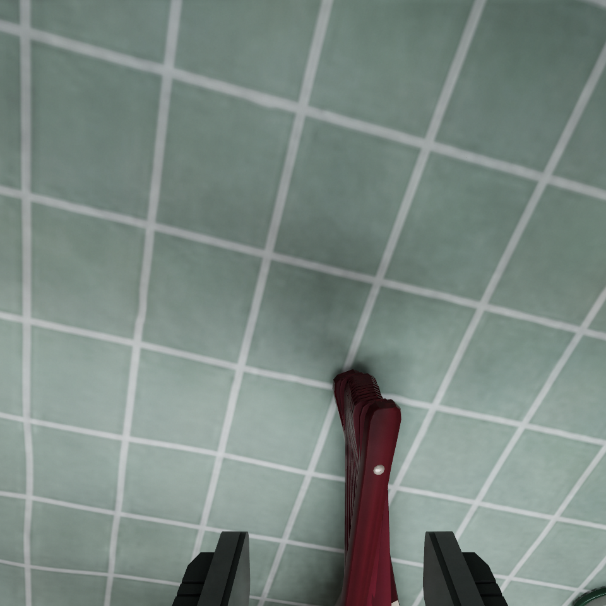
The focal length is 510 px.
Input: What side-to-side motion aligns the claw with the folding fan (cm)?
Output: Right by 1.0 cm
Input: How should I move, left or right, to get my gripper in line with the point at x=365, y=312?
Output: Right
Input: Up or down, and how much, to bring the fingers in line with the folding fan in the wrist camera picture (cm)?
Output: Up by 2.5 cm
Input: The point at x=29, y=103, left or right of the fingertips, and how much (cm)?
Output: Left by 8.7 cm
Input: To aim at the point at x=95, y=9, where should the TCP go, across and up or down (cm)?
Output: Left by 6.4 cm, then up by 14.6 cm
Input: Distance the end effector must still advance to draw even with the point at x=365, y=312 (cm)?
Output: 5.6 cm
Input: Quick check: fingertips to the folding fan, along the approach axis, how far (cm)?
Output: 4.1 cm
